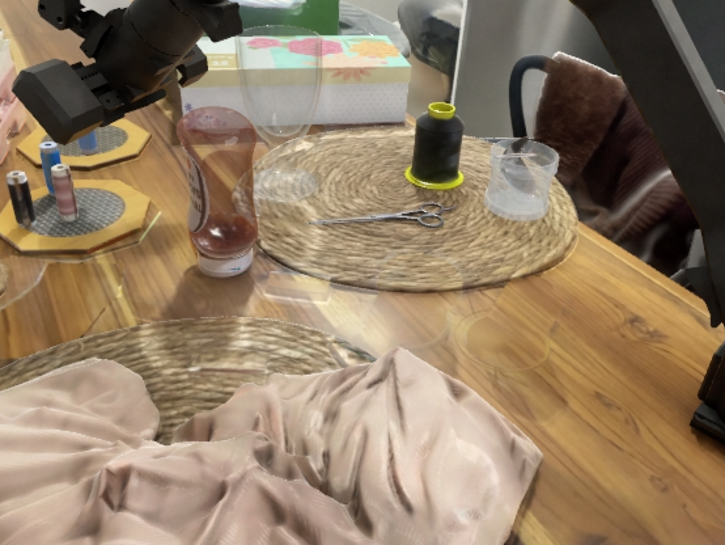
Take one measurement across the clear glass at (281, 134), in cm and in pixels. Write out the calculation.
True size ≈ 17.7 cm
Edge pixels: (277, 24), (284, 200)
Size in pixels = √((284 - 277)² + (200 - 24)²) = 176 px
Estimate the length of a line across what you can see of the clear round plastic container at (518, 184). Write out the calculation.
True size ≈ 6.1 cm
Edge pixels: (489, 176), (550, 184)
Size in pixels = √((550 - 489)² + (184 - 176)²) = 62 px
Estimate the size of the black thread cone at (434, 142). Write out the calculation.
True size ≈ 9.4 cm
Edge pixels: (433, 189), (435, 102)
Size in pixels = √((435 - 433)² + (189 - 102)²) = 87 px
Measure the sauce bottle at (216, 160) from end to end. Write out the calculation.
True size ≈ 12.4 cm
Edge pixels: (215, 106), (219, 257)
Size in pixels = √((219 - 215)² + (257 - 106)²) = 151 px
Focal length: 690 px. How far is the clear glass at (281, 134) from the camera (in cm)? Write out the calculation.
Depth = focal length · true size / size in pixels = 690 · 17.7 / 176 = 69.4 cm
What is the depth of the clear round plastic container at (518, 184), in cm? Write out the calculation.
Depth = focal length · true size / size in pixels = 690 · 6.1 / 62 = 67.9 cm
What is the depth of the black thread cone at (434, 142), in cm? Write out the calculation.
Depth = focal length · true size / size in pixels = 690 · 9.4 / 87 = 74.6 cm
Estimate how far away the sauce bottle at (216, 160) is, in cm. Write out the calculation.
Depth = focal length · true size / size in pixels = 690 · 12.4 / 151 = 56.7 cm
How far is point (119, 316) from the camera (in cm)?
55.0
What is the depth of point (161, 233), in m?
0.657
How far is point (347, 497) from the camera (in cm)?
37.1
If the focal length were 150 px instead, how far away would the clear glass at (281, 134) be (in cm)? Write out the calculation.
Depth = focal length · true size / size in pixels = 150 · 17.7 / 176 = 15.1 cm
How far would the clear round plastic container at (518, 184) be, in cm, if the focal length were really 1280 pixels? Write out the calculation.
Depth = focal length · true size / size in pixels = 1280 · 6.1 / 62 = 125.9 cm
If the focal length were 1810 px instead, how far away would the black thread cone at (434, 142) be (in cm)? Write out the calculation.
Depth = focal length · true size / size in pixels = 1810 · 9.4 / 87 = 195.6 cm
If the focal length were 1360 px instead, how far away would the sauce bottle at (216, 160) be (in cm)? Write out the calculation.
Depth = focal length · true size / size in pixels = 1360 · 12.4 / 151 = 111.7 cm
